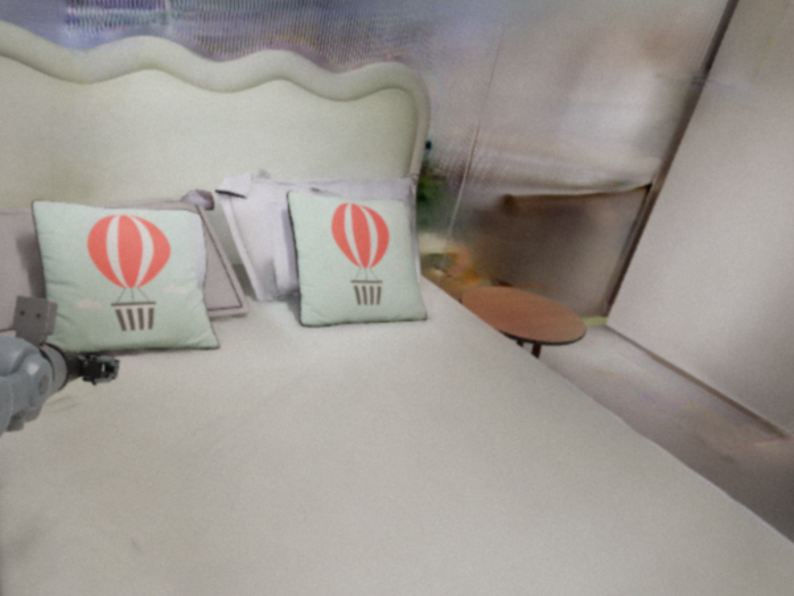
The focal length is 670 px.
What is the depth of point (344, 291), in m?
1.98
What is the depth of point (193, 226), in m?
1.83
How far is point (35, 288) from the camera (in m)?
1.73
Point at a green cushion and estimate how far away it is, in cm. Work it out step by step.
Pixel: (145, 294)
Opposite edges: (42, 276), (206, 273)
Size in the image = sqrt((206 - 42)**2 + (276 - 273)**2) = 164 px
True size ~ 41.2 cm
Depth = focal length * true size / size in the image = 670 * 41.2 / 164 = 168.3 cm
